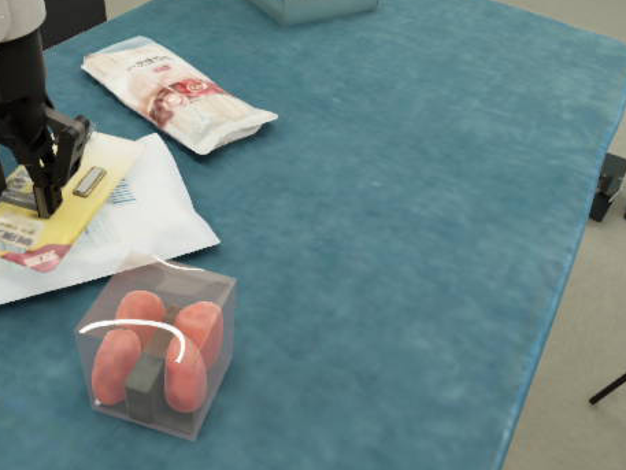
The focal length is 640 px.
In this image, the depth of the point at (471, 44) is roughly 1013 mm.
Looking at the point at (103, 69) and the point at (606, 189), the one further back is the point at (606, 189).
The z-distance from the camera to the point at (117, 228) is 592 mm.
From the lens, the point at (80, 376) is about 504 mm away.
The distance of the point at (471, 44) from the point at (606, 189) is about 1085 mm.
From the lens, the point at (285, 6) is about 959 mm away.
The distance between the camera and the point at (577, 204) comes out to 740 mm.
